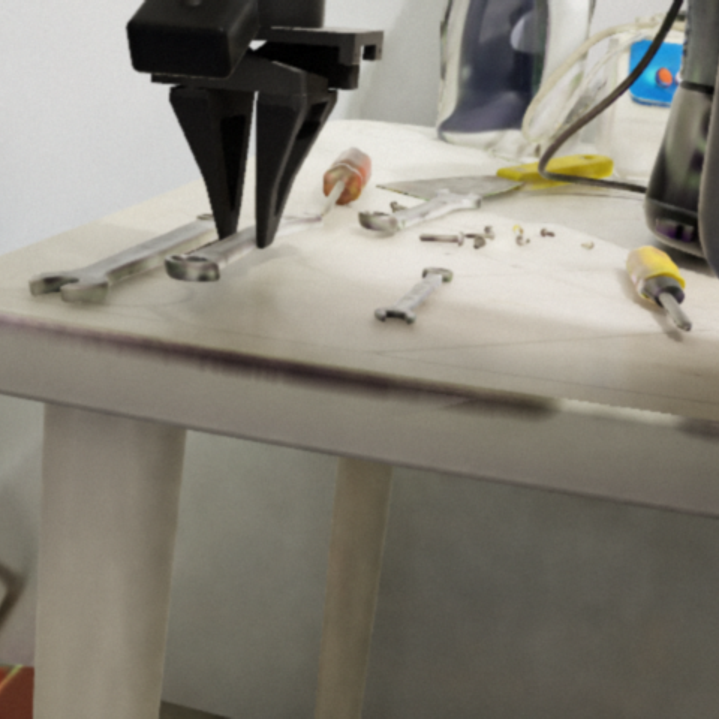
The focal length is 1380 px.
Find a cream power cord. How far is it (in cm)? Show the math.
Location: (650, 26)
Opposite edges: (522, 132), (636, 22)
Size in the image = √((636 − 522)² + (132 − 22)²) = 158 px
Physical size ≈ 12.6 cm
Distance from the camera = focal length × physical size / size in the image = 1380 × 12.6 / 158 = 110.1 cm
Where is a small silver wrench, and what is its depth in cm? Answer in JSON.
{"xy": [420, 291], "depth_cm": 63.5}
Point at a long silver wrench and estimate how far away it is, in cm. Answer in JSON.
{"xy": [192, 234], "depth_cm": 71.5}
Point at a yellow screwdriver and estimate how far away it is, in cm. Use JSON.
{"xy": [659, 276], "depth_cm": 66.0}
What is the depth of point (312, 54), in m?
0.635
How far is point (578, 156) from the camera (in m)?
1.026
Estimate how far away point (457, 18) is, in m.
1.177
